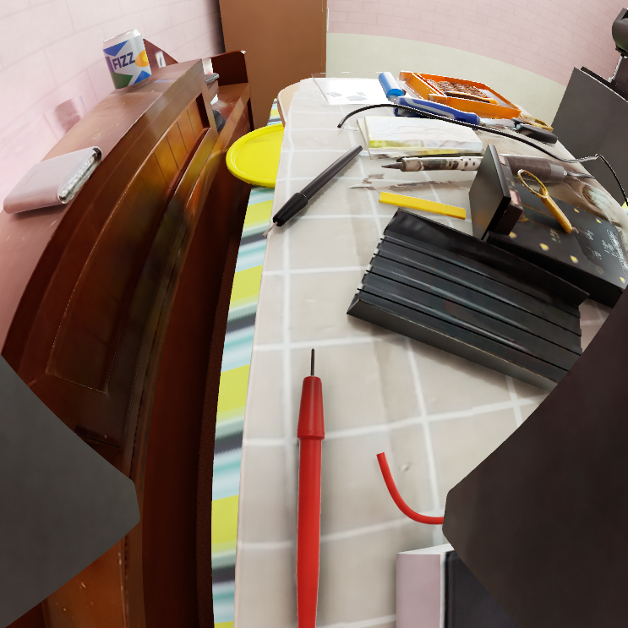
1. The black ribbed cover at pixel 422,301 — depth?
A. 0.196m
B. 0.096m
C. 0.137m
C. 0.137m
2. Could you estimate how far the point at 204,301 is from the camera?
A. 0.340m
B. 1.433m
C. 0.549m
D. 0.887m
C. 0.549m
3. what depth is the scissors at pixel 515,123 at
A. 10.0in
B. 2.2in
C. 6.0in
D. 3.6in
A. 10.0in
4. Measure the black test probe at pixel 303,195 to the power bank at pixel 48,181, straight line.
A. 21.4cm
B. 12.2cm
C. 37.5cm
A. 21.4cm
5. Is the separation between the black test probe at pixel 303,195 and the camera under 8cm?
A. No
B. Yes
A. No
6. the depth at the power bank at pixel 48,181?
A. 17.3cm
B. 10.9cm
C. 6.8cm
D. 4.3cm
A. 17.3cm
